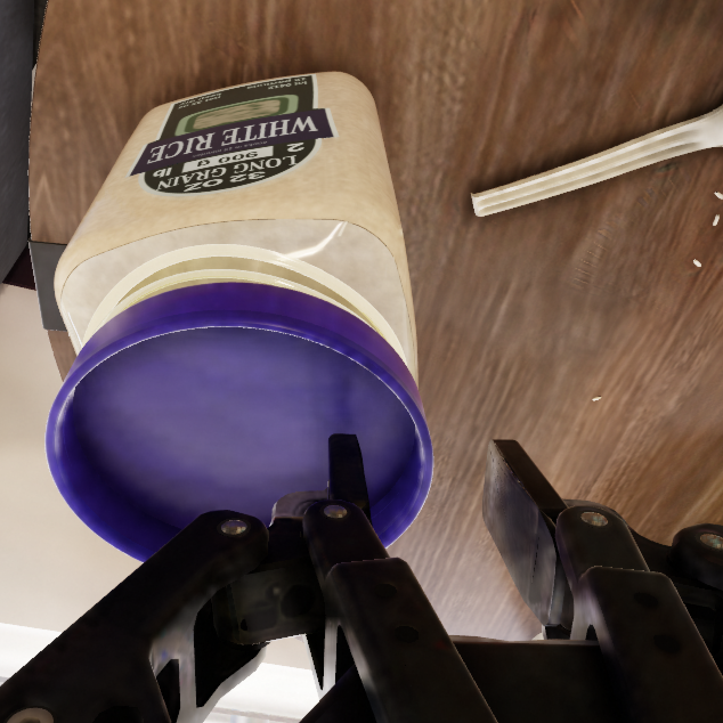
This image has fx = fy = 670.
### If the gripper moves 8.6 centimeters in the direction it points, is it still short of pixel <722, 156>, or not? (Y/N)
Y.

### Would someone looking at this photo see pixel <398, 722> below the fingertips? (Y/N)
Y.

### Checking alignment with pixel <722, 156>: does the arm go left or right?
Right.

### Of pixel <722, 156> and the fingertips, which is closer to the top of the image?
Pixel <722, 156>.

